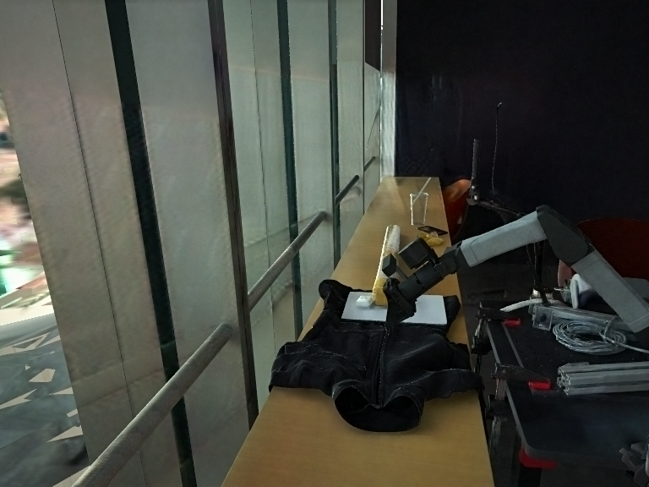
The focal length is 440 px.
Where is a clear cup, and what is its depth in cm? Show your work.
Position in the image: (416, 202)
Edges: (417, 225), (419, 198)
Apparent span = √((419 − 417)² + (225 − 198)²) = 27 px
Actual span ≈ 14.5 cm
Distance from the camera = focal length × actual span / apparent span = 440 × 14.5 / 27 = 236.3 cm
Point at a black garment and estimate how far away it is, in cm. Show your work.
Position in the image: (424, 374)
Edges: (282, 346), (472, 371)
Apparent span = √((472 − 282)² + (371 − 346)²) = 192 px
Actual span ≈ 46.8 cm
Distance from the camera = focal length × actual span / apparent span = 440 × 46.8 / 192 = 107.2 cm
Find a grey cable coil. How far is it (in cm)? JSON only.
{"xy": [598, 348], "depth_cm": 99.0}
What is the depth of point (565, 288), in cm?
119.1
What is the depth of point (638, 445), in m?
0.734
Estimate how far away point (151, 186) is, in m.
0.876
